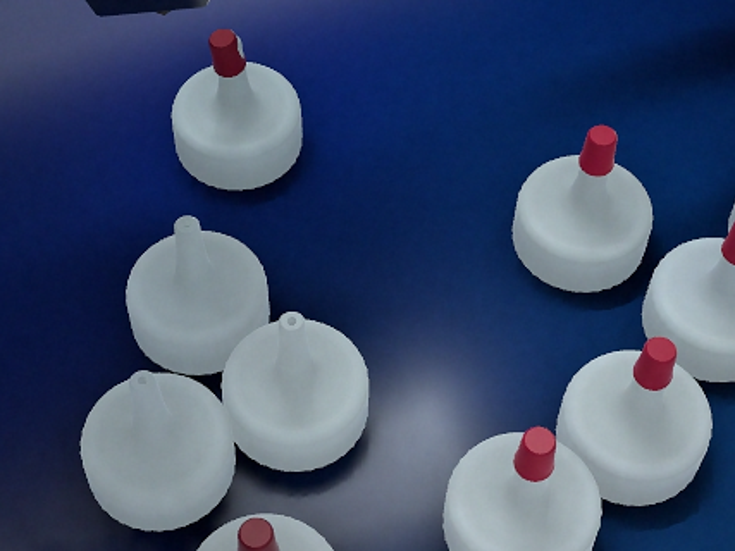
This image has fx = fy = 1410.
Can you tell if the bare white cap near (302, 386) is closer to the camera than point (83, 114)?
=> yes
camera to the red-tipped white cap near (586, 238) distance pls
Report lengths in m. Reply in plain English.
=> It's 0.335 m away.
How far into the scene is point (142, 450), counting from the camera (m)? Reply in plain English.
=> Roughly 0.299 m from the viewpoint.
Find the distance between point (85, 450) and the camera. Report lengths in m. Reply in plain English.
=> Close to 0.302 m.
